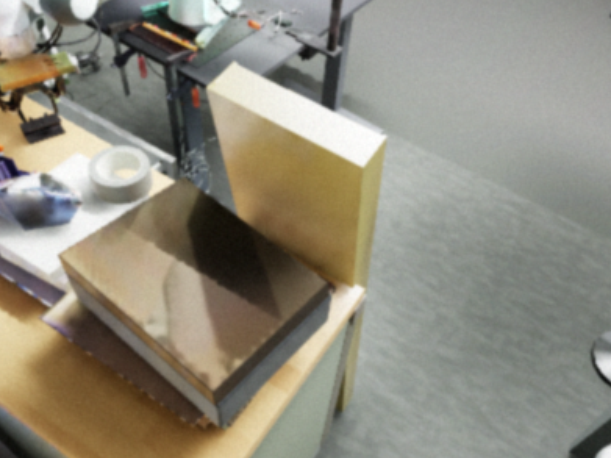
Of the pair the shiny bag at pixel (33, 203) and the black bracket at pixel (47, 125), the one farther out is the black bracket.
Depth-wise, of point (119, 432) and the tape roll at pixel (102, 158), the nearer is point (119, 432).
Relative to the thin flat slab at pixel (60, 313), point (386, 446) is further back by 88.1 cm.
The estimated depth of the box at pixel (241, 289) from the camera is 84.5 cm.
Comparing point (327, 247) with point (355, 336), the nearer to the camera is point (327, 247).
